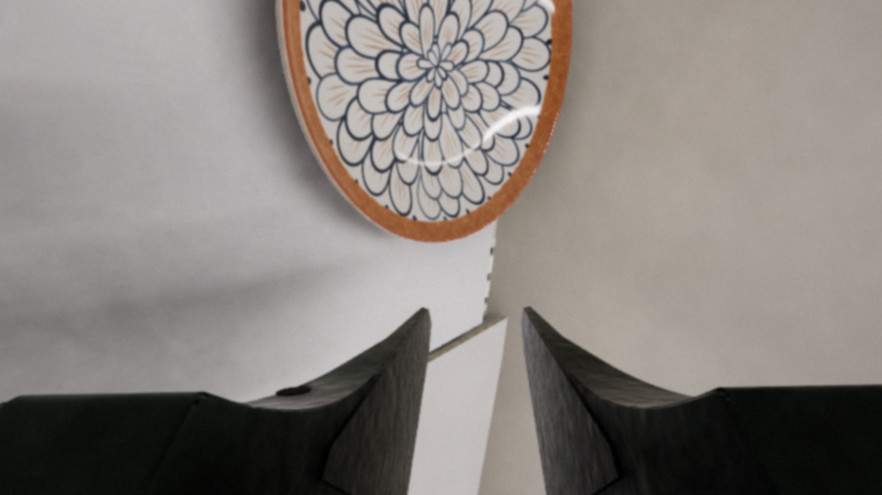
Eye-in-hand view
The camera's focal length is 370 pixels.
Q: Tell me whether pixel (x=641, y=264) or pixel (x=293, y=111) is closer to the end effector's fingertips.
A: Pixel (x=293, y=111).
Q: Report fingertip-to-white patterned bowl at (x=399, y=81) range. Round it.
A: About 14 cm.
